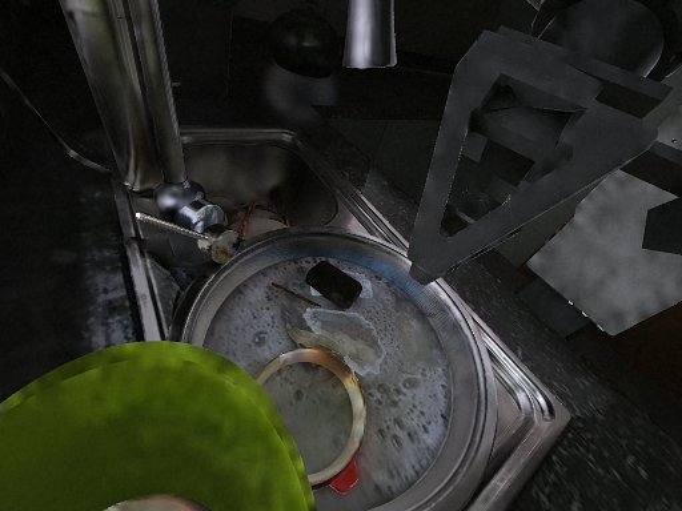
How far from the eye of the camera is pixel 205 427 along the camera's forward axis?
0.657 ft

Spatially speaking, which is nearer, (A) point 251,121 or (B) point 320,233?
(B) point 320,233

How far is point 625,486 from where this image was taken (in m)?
0.28

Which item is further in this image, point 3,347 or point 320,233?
point 320,233

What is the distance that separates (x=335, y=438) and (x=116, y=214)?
0.37m

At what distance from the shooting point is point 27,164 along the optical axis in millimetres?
375

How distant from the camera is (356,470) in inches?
10.29

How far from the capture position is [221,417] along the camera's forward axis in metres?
0.20

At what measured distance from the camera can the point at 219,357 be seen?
6.91 inches

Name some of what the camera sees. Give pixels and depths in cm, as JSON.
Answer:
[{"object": "cable", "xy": [36, 117], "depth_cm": 37.1}, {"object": "dark brown sponge", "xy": [324, 274], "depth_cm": 40.5}, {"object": "mixer lever", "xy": [219, 245], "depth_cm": 29.2}, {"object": "black rounded container", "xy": [311, 56], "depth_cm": 89.5}]

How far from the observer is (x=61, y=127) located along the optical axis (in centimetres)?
44.7

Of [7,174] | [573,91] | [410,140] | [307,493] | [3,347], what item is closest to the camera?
[573,91]

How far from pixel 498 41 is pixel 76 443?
295 mm

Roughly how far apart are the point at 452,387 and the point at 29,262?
485 mm

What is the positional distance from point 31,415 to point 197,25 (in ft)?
2.19

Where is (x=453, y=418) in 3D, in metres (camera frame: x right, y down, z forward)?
(0.127, 0.184, 0.317)

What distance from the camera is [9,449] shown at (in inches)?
5.61

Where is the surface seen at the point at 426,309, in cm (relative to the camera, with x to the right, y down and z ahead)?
(12.8, 8.0, 41.7)
